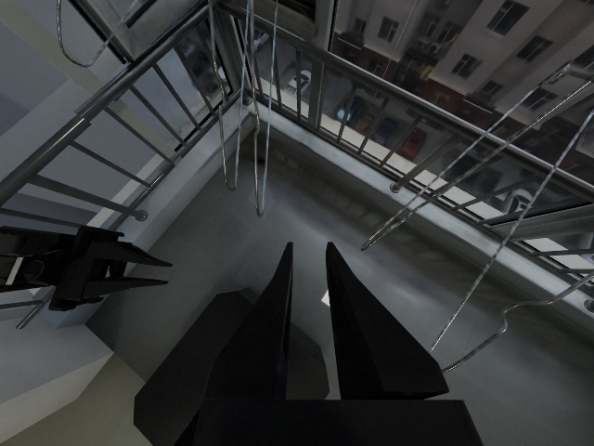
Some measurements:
farther from lens, the silvery wire hanger located at (59, 32) or the metal balcony railing located at (444, 118): metal balcony railing
farther from lens, the point at (199, 5) or the point at (133, 260): point at (199, 5)
farther from lens, the point at (79, 413) or the point at (164, 21): point at (79, 413)
farther from lens, the point at (185, 386) or the point at (393, 95): point at (185, 386)
